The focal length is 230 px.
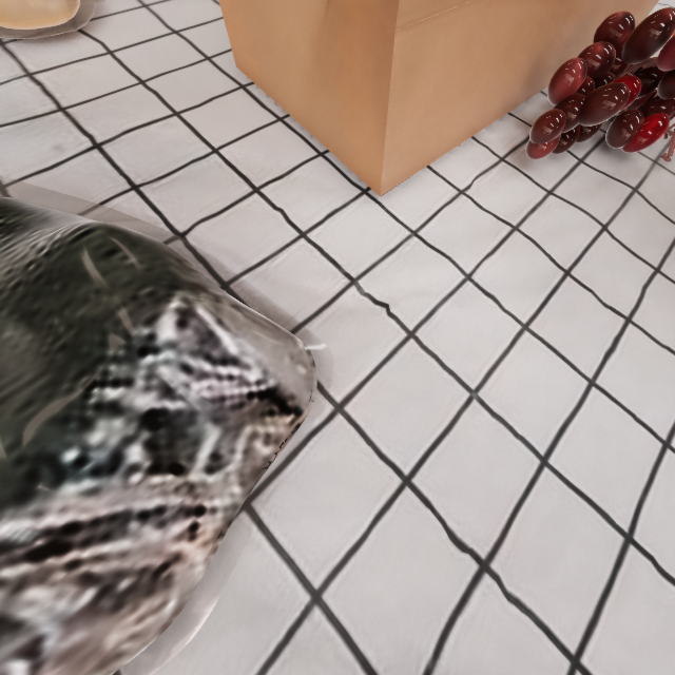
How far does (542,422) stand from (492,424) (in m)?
0.024

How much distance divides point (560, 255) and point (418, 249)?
3.37 inches

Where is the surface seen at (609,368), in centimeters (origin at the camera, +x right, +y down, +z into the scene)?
(13.4, 1.5, 11.5)

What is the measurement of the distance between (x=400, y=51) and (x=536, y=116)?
16.6cm

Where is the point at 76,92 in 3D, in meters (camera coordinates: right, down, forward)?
(-0.156, -0.147, 0.138)

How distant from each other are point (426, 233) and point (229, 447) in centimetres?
13.7

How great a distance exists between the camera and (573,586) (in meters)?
0.085

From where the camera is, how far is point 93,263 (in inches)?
2.58

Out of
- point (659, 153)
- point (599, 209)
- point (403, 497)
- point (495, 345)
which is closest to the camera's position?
point (403, 497)

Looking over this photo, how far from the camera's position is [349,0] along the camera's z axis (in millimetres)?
99

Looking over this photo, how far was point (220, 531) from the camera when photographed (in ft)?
0.213

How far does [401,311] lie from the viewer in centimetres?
11.2

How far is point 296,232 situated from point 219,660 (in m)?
0.160

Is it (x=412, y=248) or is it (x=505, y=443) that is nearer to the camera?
(x=505, y=443)

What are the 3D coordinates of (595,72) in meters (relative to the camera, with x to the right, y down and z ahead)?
(0.164, -0.169, 0.147)

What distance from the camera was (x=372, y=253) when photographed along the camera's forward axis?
12.2 cm

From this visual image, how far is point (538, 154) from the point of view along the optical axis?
140 millimetres

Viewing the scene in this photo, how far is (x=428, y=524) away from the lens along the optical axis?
0.088 meters

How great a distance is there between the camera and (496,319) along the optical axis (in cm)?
11.7

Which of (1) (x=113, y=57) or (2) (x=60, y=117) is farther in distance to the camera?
(1) (x=113, y=57)

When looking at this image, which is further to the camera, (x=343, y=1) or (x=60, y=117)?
(x=60, y=117)

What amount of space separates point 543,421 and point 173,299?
0.151 meters

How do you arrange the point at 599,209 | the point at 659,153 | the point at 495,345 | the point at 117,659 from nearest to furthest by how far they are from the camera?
1. the point at 117,659
2. the point at 495,345
3. the point at 599,209
4. the point at 659,153
